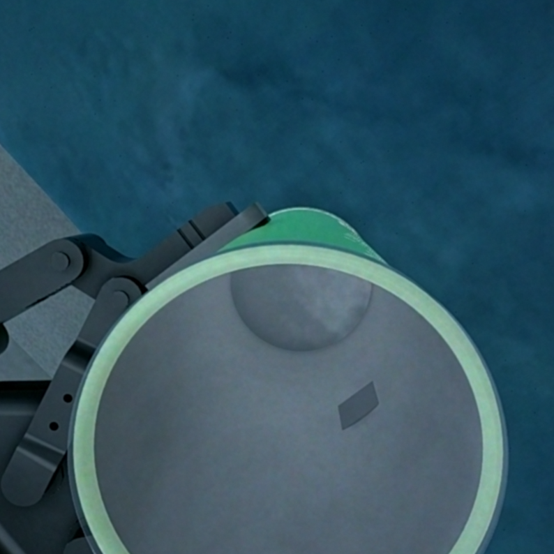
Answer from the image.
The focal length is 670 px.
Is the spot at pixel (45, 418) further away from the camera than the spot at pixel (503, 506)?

no

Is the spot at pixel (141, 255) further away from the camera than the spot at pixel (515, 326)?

yes

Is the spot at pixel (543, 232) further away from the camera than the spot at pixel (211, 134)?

no

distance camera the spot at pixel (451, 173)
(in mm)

295 mm

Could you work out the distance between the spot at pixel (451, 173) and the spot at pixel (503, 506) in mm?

182 mm

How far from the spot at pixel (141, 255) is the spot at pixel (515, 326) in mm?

207 mm

